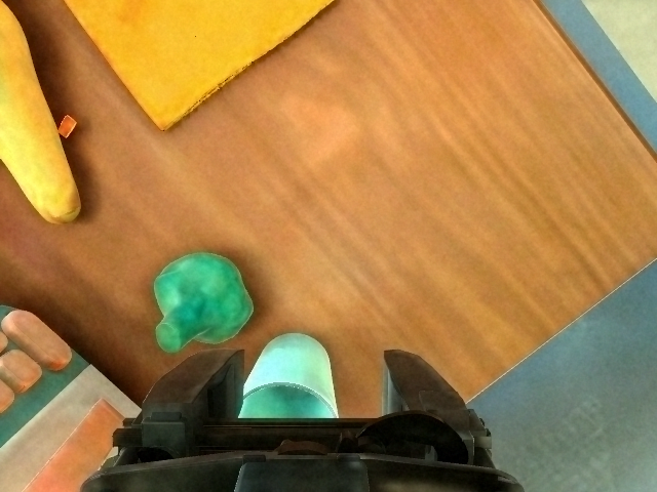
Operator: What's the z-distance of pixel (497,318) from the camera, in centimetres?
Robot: 28.3 cm
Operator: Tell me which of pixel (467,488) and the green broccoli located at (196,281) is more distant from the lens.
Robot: The green broccoli located at (196,281)
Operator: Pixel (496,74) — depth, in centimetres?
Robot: 25.5 cm
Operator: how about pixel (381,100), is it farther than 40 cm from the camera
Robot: Nope
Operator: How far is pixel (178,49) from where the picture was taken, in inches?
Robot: 9.8 in
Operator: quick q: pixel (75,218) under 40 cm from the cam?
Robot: Yep
